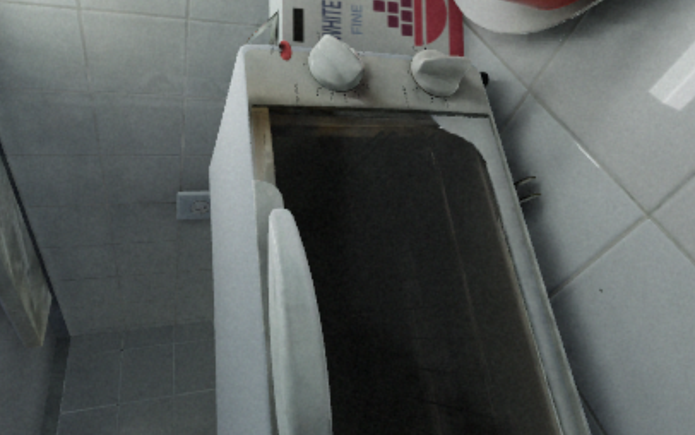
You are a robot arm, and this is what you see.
Depth estimate for the spot at pixel 225,76, please.
Relative to the camera, the spot at pixel 225,76 sits at a depth of 51.9 cm.
Say the depth of the spot at pixel 314,105.
The distance from the camera to the spot at pixel 314,105 is 25.6 cm.
Along the camera's depth axis, how much farther is the spot at pixel 189,290 than the spot at pixel 259,346?
The offset in depth of the spot at pixel 189,290 relative to the spot at pixel 259,346 is 71.1 cm.
Of the two, the spot at pixel 550,244 and the spot at pixel 348,113, which one is farther back?
In this photo, of the spot at pixel 550,244 and the spot at pixel 348,113, the more distant one is the spot at pixel 550,244.
How much distance lies between the spot at pixel 550,244 and the spot at pixel 225,76, point to point?
Between the spot at pixel 550,244 and the spot at pixel 225,76, the distance is 41.2 cm.
How far does the camera sit from the spot at pixel 538,53?
The distance from the camera to the spot at pixel 538,53 comes out to 30.2 cm.
